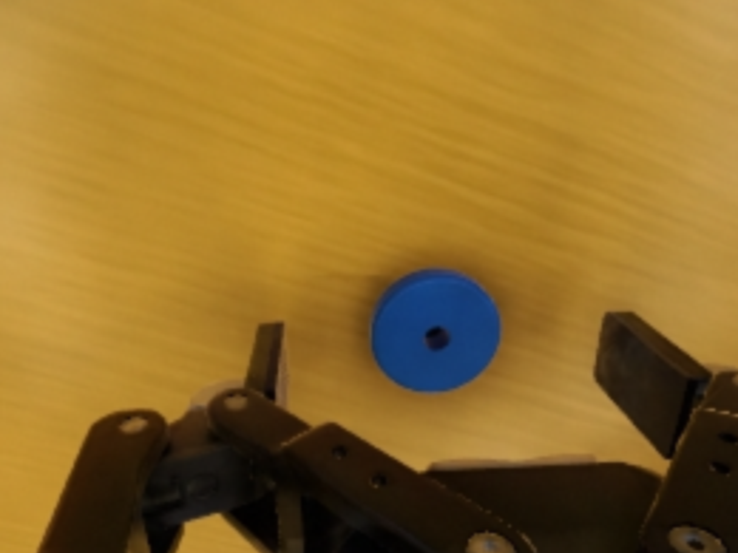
Distance, the spot at pixel (699, 455) to the blue disc at (395, 307) (cm)? No need to be exact. Use a full sentence.
Answer:
Between the spot at pixel (699, 455) and the blue disc at (395, 307), the distance is 9 cm.
How much distance separates the camera from the blue disc at (395, 307) (cm)? No need to be exact. Use a full sentence.
Answer:
The distance from the camera to the blue disc at (395, 307) comes out to 16 cm.
When you look at this picture and think about how far things are from the camera, which would you say is nearer, the spot at pixel (285, 75) or the spot at pixel (699, 455)? Use a full sentence.
Answer:
Comparing the spot at pixel (285, 75) with the spot at pixel (699, 455), the nearer to the camera is the spot at pixel (699, 455).
How far does the spot at pixel (254, 540) lie from the point of view of this shot (cm)? No need to be exact. Use a full sentence.
Answer:
The camera depth at the spot at pixel (254, 540) is 11 cm.
Which is further off, the spot at pixel (515, 163) or the spot at pixel (63, 551)? Use a full sentence.
Answer:
In this photo, of the spot at pixel (515, 163) and the spot at pixel (63, 551), the more distant one is the spot at pixel (515, 163).
